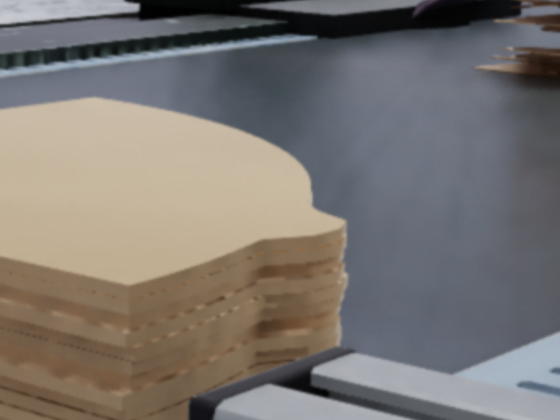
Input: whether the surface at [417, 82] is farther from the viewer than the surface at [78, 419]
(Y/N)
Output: Y
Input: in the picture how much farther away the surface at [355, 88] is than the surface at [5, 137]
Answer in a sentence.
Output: The depth of the surface at [355, 88] exceeds that of the surface at [5, 137] by 36.7 cm.
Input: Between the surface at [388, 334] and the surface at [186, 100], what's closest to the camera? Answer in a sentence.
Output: Of the two, the surface at [388, 334] and the surface at [186, 100], the one nearest the camera is the surface at [388, 334].
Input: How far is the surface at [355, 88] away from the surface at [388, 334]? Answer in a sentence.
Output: The estimated distance from the surface at [388, 334] to the surface at [355, 88] is 35.2 cm.
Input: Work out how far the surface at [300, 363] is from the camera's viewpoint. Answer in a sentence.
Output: The camera is separated from the surface at [300, 363] by 21.4 cm.
